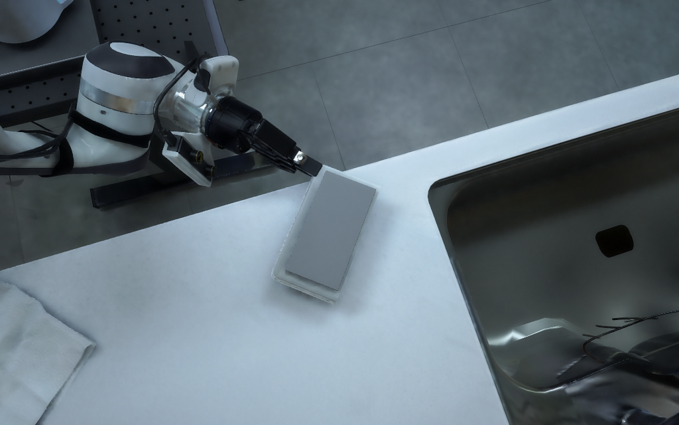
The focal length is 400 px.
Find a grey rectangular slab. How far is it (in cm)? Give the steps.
Pixel: (321, 228)
Opposite edges: (302, 291), (348, 174)
Size in the image = sqrt((348 - 302)^2 + (291 - 174)^2) = 126 px
Physical size ≈ 17.5 cm
Distance = focal length * physical size / size in the image = 400 * 17.5 / 126 = 55.6 cm
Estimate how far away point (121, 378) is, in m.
0.554
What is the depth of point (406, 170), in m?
0.634
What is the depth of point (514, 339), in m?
0.794
